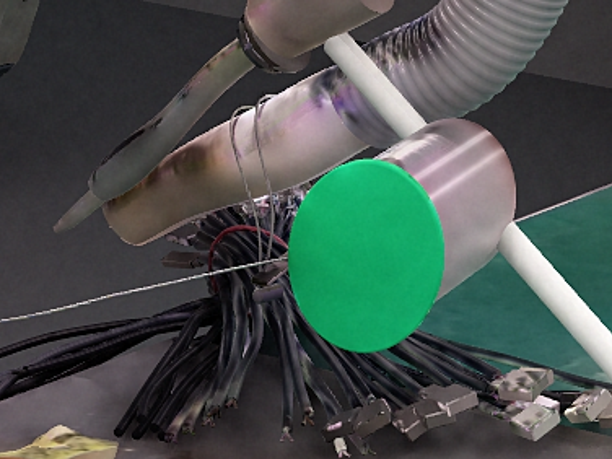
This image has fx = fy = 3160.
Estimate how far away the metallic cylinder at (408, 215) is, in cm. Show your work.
Real span ≈ 8.7 cm
Edge pixels: (302, 313), (494, 137)
Span in the image = √((494 - 302)² + (313 - 137)²) = 260 px
Depth = focal length × real span / span in the image = 3160 × 8.7 / 260 = 105.7 cm
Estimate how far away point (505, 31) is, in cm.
108.4
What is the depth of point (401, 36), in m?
1.104
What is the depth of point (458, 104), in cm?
110.5
